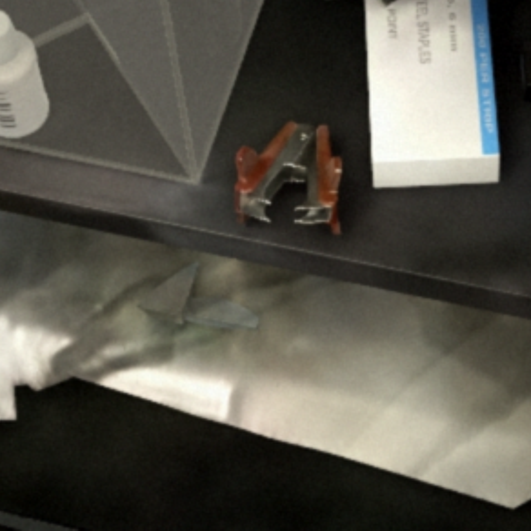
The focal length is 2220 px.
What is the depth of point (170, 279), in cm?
128.6
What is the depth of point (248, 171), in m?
0.938
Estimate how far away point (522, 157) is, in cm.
95.8
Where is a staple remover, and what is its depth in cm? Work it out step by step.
Location: (268, 170)
Edges: (238, 174), (339, 179)
Apparent span = √((339 − 238)² + (179 − 174)²) = 101 px
Actual span ≈ 4.3 cm
Distance from the camera = focal length × actual span ÷ apparent span = 2220 × 4.3 ÷ 101 = 94.5 cm
